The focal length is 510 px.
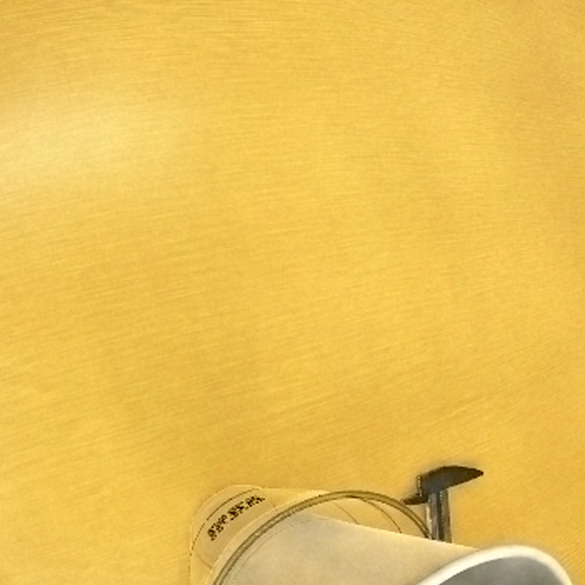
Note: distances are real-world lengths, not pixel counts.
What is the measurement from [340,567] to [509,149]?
13.34 inches

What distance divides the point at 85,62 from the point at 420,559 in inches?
10.37

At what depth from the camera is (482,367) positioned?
31.3cm

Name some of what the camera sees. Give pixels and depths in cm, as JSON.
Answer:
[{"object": "metal caliper", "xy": [427, 487], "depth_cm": 28.0}]

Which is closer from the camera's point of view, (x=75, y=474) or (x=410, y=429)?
(x=75, y=474)

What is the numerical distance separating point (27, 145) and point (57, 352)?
0.102m

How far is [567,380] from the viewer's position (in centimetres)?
35.2

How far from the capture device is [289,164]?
273 mm

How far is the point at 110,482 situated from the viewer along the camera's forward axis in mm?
213

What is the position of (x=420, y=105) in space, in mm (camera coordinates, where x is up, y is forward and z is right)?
(127, 319, 85)

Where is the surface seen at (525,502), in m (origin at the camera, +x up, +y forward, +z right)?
(-0.146, 0.321, 0.174)

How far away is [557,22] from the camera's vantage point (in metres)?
0.423

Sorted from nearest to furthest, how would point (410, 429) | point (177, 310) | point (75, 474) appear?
point (75, 474) → point (177, 310) → point (410, 429)

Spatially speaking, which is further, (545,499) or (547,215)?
(547,215)

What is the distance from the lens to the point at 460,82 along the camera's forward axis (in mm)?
340

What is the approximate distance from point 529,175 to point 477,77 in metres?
0.084

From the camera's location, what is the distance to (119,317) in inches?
8.90

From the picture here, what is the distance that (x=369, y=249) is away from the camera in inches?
11.28
